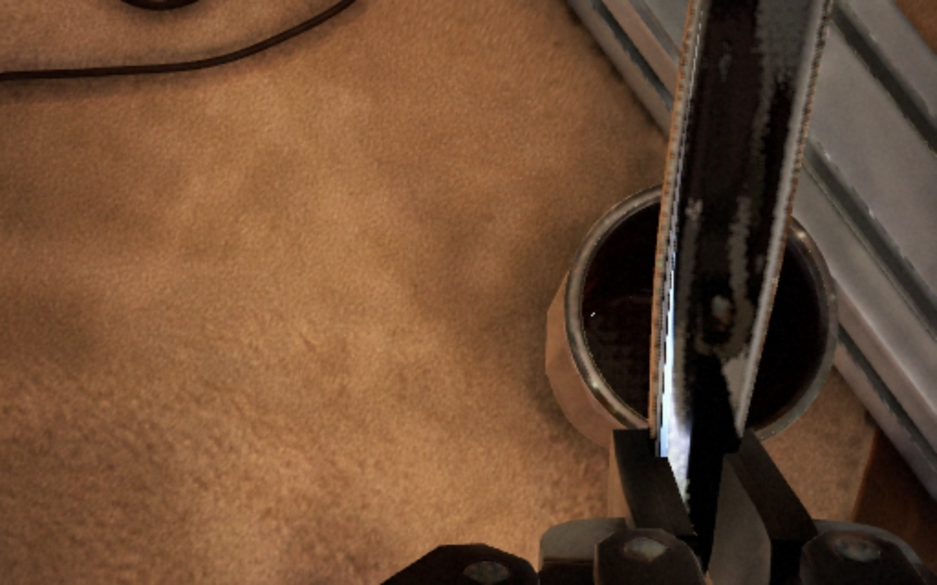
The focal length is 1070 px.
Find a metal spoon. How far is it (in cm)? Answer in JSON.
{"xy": [705, 355], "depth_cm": 14.6}
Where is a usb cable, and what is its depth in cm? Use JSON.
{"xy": [185, 64], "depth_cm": 38.2}
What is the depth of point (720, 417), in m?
0.15
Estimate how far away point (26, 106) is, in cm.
37.9
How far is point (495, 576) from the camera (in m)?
0.12
